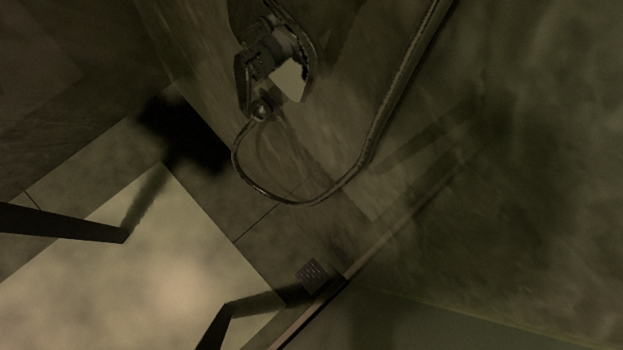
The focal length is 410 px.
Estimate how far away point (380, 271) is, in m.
0.991
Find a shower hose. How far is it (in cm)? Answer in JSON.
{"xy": [423, 37], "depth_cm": 29.2}
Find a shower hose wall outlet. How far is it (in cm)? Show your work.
Pixel: (260, 109)
Opposite edges: (258, 89), (267, 117)
Size in pixels = √((267 - 258)² + (117 - 89)²) = 29 px
Physical size ≈ 5.5 cm
Distance from the camera = focal length × physical size / size in pixels = 410 × 5.5 / 29 = 77.8 cm
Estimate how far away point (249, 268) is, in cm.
150.1
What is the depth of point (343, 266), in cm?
138.5
